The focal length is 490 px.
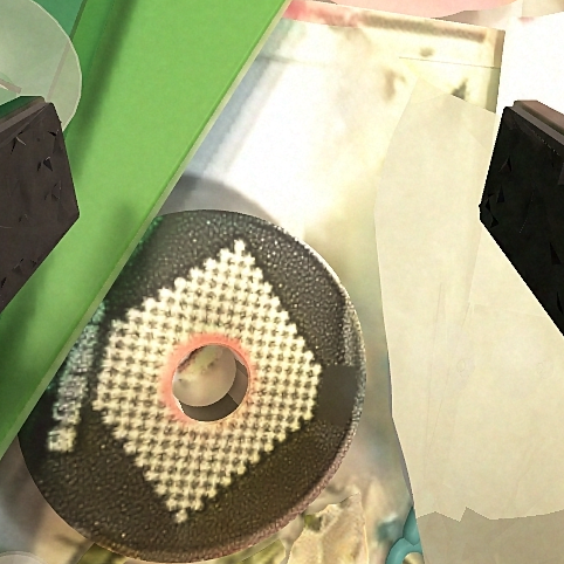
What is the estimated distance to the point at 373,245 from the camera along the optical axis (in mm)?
274

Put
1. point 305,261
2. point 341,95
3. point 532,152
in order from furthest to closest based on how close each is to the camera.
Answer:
point 341,95, point 305,261, point 532,152

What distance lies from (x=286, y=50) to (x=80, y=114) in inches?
4.99

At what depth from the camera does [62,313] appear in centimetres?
16.6

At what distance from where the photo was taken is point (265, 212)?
25.2 cm

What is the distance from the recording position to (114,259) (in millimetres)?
172

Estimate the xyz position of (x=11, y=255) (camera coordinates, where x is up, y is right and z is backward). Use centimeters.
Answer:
(0.4, -4.0, -7.3)

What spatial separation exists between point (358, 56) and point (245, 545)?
9.92 inches

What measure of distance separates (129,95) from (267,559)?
22.9 cm

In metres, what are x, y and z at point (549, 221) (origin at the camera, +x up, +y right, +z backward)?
(0.009, 0.038, -0.069)

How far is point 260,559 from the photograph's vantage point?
0.845ft

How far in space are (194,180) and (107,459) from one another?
12.9 cm

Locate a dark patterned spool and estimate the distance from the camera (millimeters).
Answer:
[219, 458], 223 millimeters

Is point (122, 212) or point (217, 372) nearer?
point (122, 212)

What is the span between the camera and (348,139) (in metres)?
0.266

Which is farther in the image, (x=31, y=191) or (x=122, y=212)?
(x=122, y=212)

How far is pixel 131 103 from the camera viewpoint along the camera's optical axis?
0.577 feet

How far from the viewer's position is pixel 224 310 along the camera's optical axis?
220 mm
